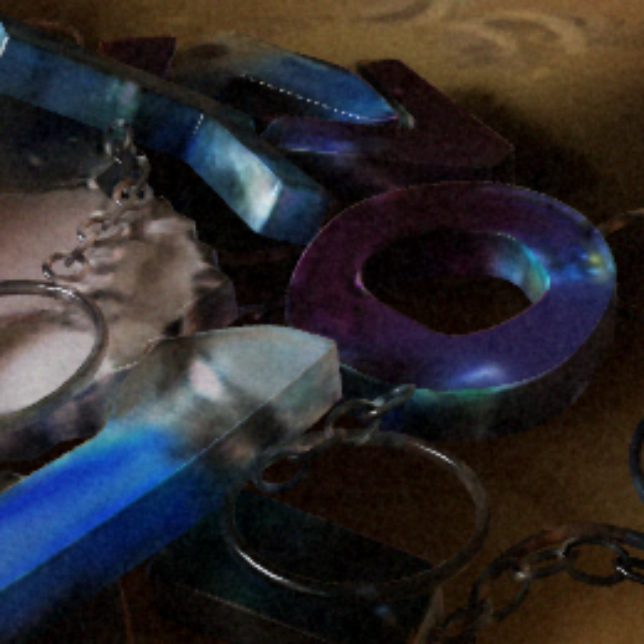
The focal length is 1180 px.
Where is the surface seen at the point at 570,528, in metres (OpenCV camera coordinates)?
(0.026, 0.021, 0.123)

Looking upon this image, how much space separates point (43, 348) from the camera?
0.137m

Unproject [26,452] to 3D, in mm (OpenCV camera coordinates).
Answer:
(-31, 13, 132)

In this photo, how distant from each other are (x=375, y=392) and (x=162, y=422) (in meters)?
0.025

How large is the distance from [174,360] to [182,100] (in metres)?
0.056

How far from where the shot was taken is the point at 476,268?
0.524 feet

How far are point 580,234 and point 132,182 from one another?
2.31 inches

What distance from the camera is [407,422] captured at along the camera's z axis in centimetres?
13.7

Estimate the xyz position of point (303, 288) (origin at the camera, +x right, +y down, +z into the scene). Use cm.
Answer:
(-0.2, -0.4, 15.0)

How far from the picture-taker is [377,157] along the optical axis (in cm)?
17.2

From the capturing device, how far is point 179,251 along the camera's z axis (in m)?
0.149

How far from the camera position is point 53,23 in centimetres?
23.0

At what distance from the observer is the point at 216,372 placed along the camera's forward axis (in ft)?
0.426

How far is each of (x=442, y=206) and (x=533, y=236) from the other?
0.014 metres

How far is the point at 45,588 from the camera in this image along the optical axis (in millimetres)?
114

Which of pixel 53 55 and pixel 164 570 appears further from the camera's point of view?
pixel 53 55

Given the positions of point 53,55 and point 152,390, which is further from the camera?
point 53,55

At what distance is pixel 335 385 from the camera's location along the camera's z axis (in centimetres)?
13.4

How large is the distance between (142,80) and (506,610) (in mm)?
96

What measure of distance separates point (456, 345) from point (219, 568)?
38 millimetres
